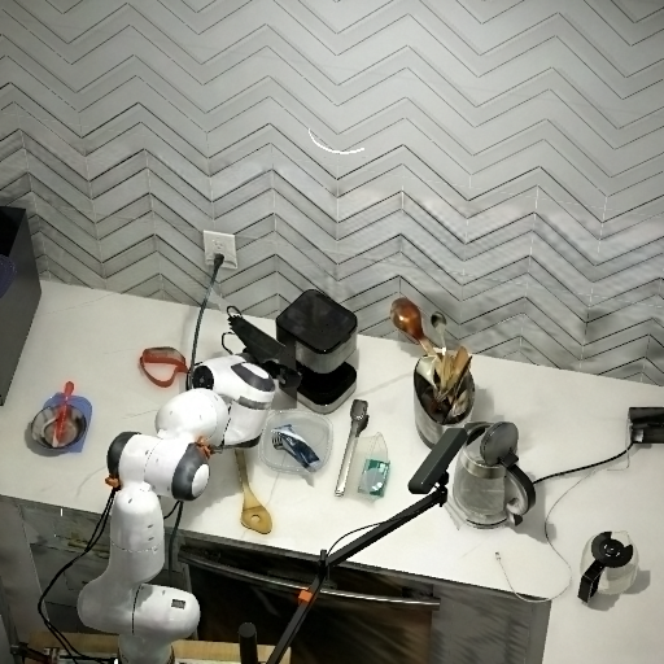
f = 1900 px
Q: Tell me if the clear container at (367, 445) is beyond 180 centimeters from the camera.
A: yes
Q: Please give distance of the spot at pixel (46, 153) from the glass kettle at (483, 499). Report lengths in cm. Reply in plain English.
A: Straight-line distance, the spot at pixel (46, 153) to the glass kettle at (483, 499): 128 centimeters.
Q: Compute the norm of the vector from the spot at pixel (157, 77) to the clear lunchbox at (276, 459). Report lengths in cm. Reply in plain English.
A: distance from the spot at pixel (157, 77) to the clear lunchbox at (276, 459) is roughly 95 centimeters
